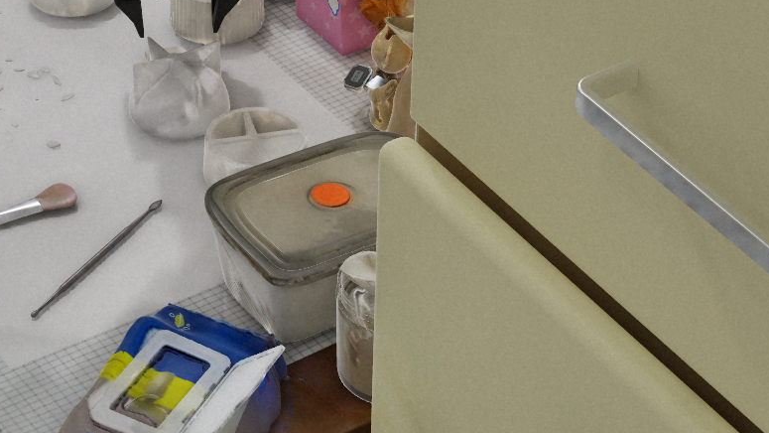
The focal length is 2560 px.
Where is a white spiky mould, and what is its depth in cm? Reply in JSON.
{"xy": [161, 83], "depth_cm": 209.0}
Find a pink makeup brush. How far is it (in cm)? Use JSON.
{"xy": [60, 198], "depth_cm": 201.3}
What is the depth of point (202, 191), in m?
2.05
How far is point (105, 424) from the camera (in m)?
1.79
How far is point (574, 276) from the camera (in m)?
1.54
